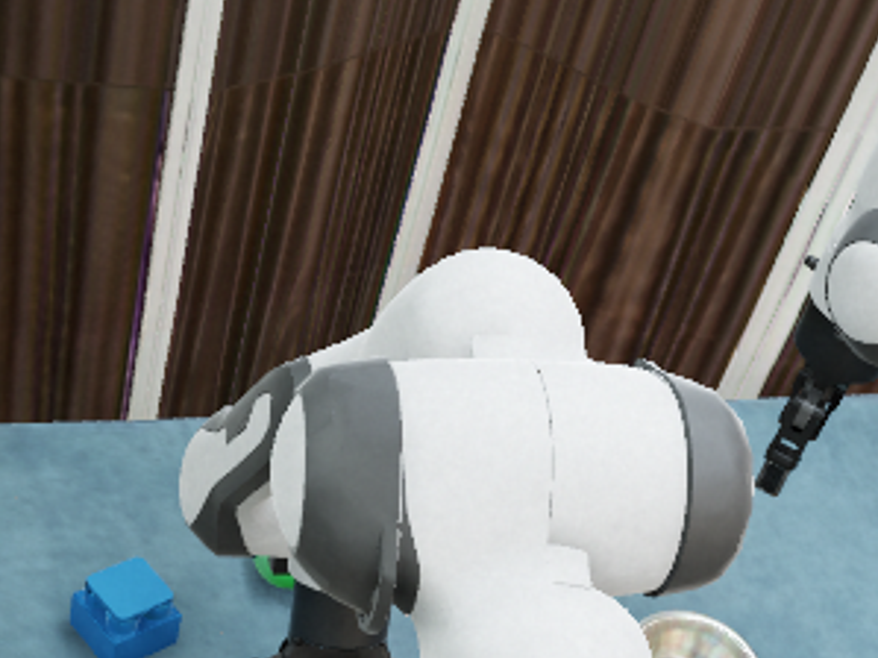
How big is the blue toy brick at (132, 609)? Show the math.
True span ~ 8.5 cm
Edges: (79, 633), (173, 591)
Apparent span = sqrt((173 - 79)**2 + (633 - 591)**2) = 103 px
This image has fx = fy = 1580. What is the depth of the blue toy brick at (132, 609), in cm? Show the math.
Distance from the camera = focal length * true span / apparent span = 1580 * 8.5 / 103 = 130.4 cm
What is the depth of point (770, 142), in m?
1.917
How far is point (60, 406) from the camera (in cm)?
181.3
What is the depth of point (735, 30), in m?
1.855
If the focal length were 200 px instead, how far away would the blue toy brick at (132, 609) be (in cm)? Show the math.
Distance from the camera = focal length * true span / apparent span = 200 * 8.5 / 103 = 16.5 cm
